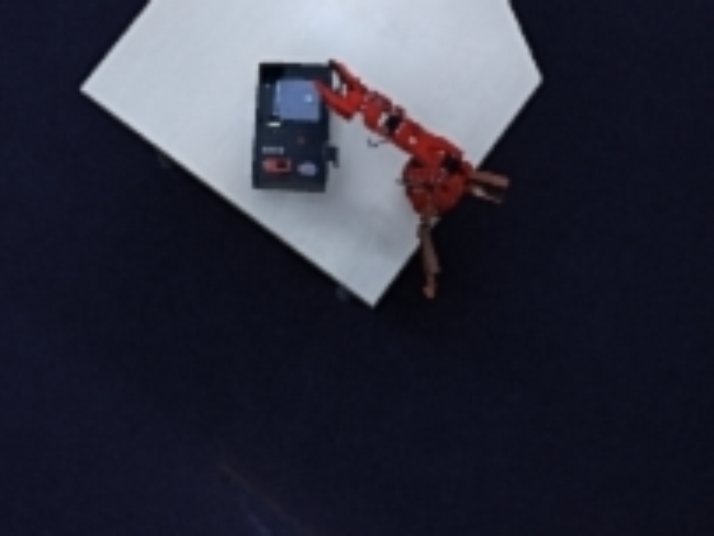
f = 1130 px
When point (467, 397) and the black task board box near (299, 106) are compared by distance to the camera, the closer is the black task board box near (299, 106).
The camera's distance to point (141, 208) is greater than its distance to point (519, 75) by 64 cm.
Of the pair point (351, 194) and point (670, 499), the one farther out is point (670, 499).
